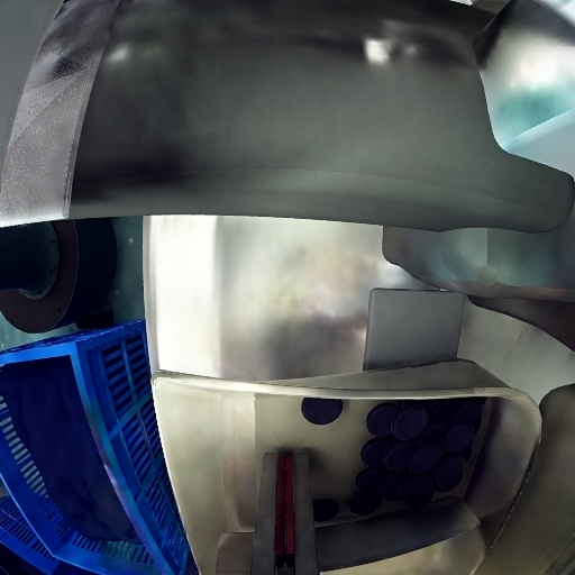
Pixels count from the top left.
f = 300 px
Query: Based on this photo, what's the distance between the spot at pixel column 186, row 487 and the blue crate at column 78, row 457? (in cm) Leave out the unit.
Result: 87.0
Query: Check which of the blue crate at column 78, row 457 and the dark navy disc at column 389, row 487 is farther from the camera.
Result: blue crate
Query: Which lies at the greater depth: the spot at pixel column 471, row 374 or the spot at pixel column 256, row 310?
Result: spot at pixel column 256, row 310
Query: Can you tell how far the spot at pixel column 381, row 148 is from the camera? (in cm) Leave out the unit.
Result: 4.5
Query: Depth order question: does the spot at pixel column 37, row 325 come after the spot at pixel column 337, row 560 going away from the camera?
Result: yep
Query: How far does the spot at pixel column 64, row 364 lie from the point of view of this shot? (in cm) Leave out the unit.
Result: 61.4
